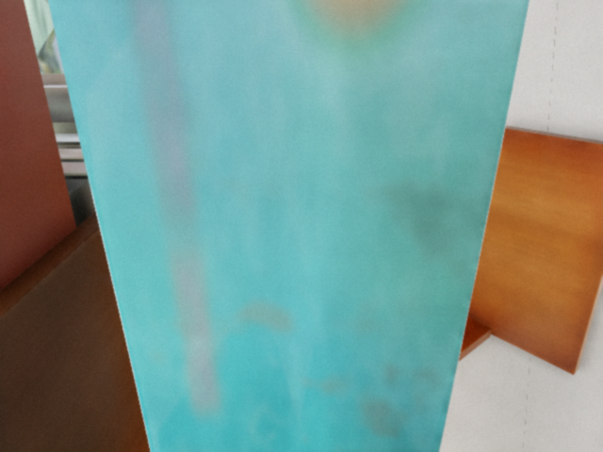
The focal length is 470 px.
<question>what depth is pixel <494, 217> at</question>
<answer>about 35.2 cm</answer>
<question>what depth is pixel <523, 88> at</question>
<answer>about 31.6 cm</answer>
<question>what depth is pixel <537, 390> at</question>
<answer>about 38.1 cm</answer>
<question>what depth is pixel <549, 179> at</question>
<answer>about 31.2 cm</answer>
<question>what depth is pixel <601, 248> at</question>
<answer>about 30.1 cm</answer>
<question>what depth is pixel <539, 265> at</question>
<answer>about 33.6 cm</answer>
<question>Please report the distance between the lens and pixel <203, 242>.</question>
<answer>about 3.0 cm</answer>
